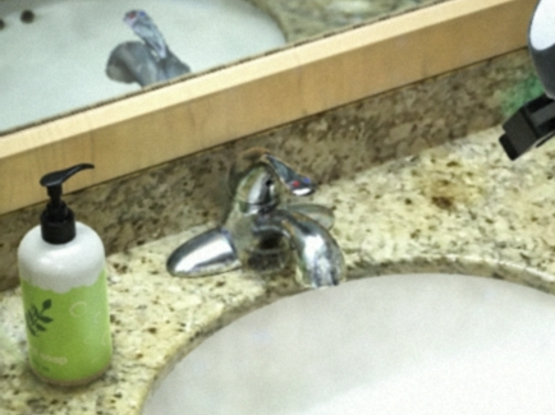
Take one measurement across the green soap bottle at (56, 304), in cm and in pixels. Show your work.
True size ≈ 6.6 cm
Opposite edges: (23, 307), (108, 300)
Apparent size = √((108 - 23)² + (307 - 300)²) = 85 px
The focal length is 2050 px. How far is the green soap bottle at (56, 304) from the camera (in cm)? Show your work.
Depth = focal length × true size / apparent size = 2050 × 6.6 / 85 = 159.2 cm
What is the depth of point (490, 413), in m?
1.793
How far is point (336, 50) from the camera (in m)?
1.763
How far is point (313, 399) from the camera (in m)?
1.822
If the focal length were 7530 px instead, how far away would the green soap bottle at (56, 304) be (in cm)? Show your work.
Depth = focal length × true size / apparent size = 7530 × 6.6 / 85 = 584.7 cm
